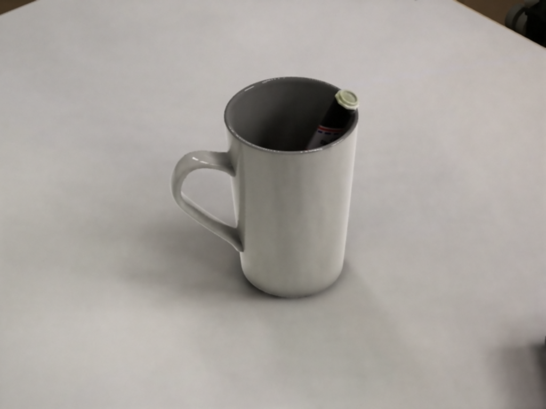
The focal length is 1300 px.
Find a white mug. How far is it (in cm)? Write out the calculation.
Pixel: (283, 209)
Endpoints: (250, 282), (272, 78)
Size in pixels = sqrt((272 - 250)**2 + (282 - 78)**2) = 205 px
True size ~ 13.9 cm
Depth = focal length * true size / size in pixels = 1300 * 13.9 / 205 = 88.1 cm
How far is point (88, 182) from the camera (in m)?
0.972
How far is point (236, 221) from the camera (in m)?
0.862
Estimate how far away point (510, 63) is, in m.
1.088
